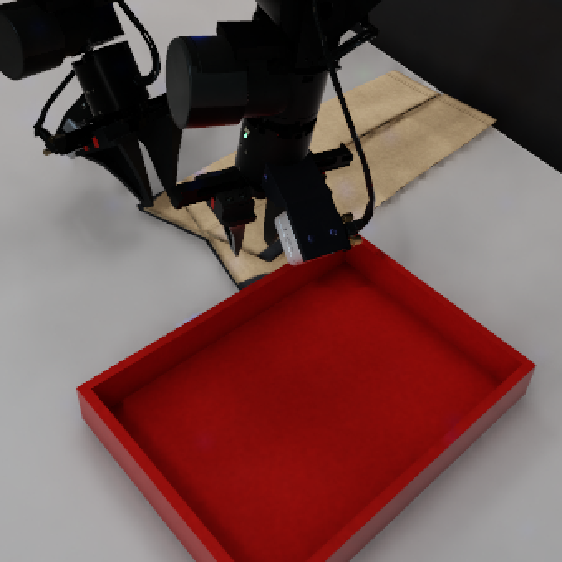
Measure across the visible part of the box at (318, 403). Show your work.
Physical span ≈ 22.1 cm
Edge pixels: (232, 295), (402, 509)
Span in the image = sqrt((402 - 232)^2 + (509 - 295)^2) = 273 px
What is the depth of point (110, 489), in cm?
54.4
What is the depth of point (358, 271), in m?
0.732
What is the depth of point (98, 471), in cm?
55.5
